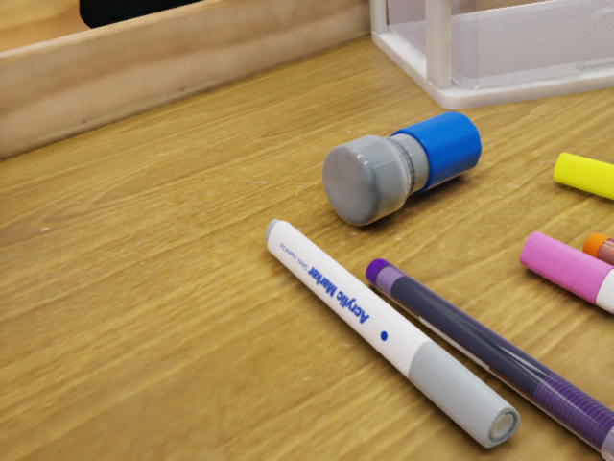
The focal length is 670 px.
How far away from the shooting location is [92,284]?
251 millimetres

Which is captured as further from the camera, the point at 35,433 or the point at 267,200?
the point at 267,200

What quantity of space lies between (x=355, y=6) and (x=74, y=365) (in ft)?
1.20

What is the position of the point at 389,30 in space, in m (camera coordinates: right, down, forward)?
(0.060, -0.147, 0.493)

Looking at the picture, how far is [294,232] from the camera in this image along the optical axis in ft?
0.79

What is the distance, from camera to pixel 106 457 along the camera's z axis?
0.18 meters

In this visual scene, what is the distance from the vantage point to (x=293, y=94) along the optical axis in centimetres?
41.5

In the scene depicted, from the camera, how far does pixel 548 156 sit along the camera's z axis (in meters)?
0.30

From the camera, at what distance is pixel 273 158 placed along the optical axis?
333mm

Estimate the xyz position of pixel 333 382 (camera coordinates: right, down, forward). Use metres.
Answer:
(0.008, 0.044, 0.192)

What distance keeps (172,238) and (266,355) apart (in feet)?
0.29

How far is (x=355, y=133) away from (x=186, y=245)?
0.12 metres

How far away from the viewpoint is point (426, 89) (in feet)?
1.29

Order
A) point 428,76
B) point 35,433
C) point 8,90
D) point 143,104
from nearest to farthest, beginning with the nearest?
point 35,433 → point 8,90 → point 428,76 → point 143,104

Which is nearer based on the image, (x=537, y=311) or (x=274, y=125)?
(x=537, y=311)

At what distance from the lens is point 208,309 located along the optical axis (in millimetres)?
230

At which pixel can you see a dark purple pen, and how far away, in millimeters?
(491, 355), 183 millimeters

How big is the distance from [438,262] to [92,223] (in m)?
0.15

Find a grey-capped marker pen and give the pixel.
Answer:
[385,328]
